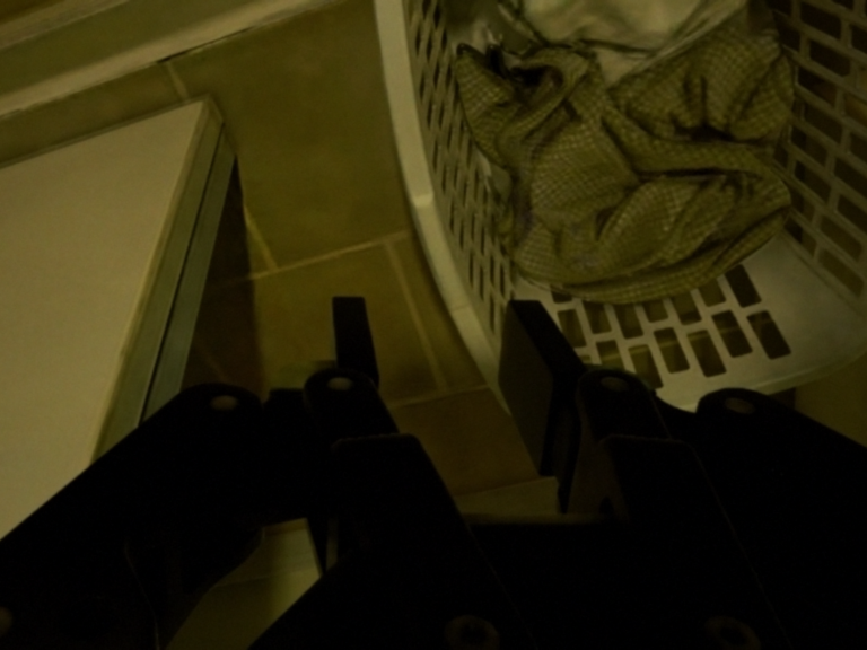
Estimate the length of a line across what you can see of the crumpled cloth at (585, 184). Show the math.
Physical size ≈ 34.2 cm
Endpoints: (467, 118), (732, 268)
Size in pixels = √((732 − 467)² + (268 − 118)²) = 305 px
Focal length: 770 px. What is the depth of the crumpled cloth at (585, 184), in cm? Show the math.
Depth = focal length × physical size / size in pixels = 770 × 34.2 / 305 = 86.3 cm
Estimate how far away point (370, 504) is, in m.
0.088
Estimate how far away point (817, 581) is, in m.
0.111
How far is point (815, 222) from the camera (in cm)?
79.3
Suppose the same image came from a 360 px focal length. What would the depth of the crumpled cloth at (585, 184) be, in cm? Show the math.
Depth = focal length × physical size / size in pixels = 360 × 34.2 / 305 = 40.4 cm
